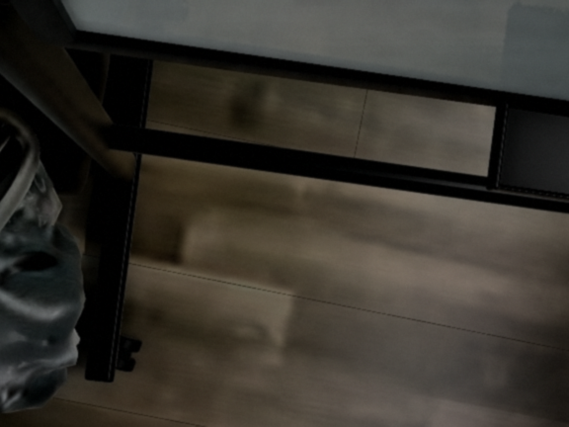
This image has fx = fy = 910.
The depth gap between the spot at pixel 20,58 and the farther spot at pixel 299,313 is 0.8 m.
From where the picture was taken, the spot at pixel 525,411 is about 1.3 m away.
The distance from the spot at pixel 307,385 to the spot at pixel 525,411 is 0.3 m.
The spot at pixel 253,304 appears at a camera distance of 1.3 m.
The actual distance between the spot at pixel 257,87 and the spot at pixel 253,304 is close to 0.3 m.
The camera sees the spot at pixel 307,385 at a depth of 1.3 m.
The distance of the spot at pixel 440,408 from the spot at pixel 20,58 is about 1.0 m.
